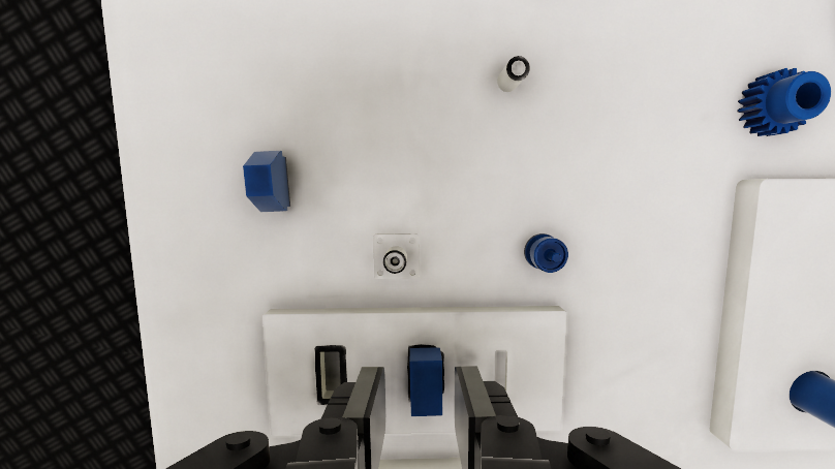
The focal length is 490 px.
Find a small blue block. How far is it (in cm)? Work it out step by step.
Pixel: (261, 178)
Opposite edges: (263, 150), (269, 211)
Apparent size = sqrt((269 - 263)^2 + (211 - 150)^2) = 61 px
Physical size: about 2.1 cm
Distance from the camera = focal length * physical size / apparent size = 490 * 2.1 / 61 = 16.9 cm
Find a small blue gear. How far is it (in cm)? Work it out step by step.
Pixel: (801, 102)
Opposite edges: (774, 71), (794, 131)
Apparent size = sqrt((794 - 774)^2 + (131 - 71)^2) = 63 px
Physical size: about 2.2 cm
Distance from the camera = focal length * physical size / apparent size = 490 * 2.2 / 63 = 17.1 cm
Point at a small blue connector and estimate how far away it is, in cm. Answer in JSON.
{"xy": [551, 250], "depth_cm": 17.8}
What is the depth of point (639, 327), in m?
0.198
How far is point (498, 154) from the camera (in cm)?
18.4
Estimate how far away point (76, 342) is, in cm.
20.0
